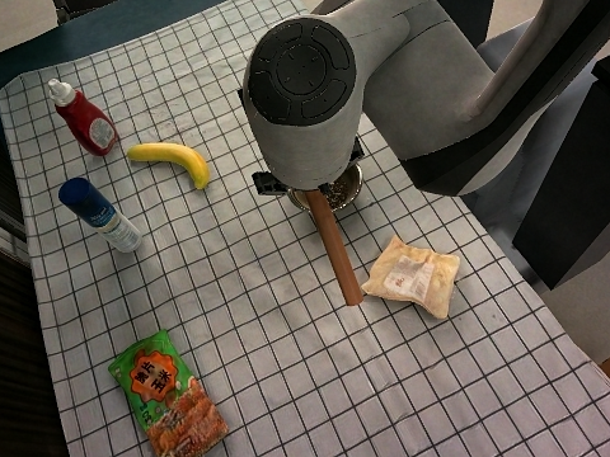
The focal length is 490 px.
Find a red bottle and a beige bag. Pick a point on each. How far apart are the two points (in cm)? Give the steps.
Red bottle: pixel (98, 135), depth ≈ 91.2 cm
Beige bag: pixel (398, 264), depth ≈ 76.1 cm
Offset across the image ≈ 59.4 cm
Depth offset = 91.2 - 76.1 = 15.1 cm
Distance = sqrt(offset across the image^2 + depth offset^2) = sqrt(59.4^2 + 15.1^2) = 61.3 cm
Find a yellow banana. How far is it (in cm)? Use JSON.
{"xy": [195, 168], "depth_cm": 88.3}
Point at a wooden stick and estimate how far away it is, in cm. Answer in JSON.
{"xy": [319, 201], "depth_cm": 63.8}
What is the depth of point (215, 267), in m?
0.823
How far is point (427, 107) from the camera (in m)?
0.343
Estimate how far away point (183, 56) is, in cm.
106.2
